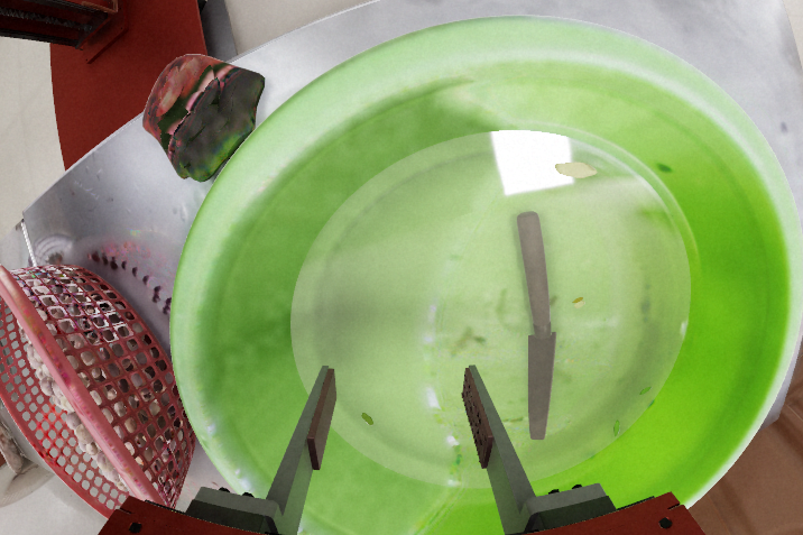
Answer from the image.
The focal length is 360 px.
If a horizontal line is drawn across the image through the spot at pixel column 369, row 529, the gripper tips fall above it.
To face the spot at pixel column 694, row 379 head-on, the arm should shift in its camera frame down.
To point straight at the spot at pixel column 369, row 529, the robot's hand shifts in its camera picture down.
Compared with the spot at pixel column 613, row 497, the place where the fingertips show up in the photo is higher.
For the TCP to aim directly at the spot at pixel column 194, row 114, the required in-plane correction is 15 cm left and 15 cm up.
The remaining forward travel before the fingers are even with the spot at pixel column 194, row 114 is 9 cm.
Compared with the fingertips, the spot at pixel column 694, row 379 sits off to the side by 24 cm right.
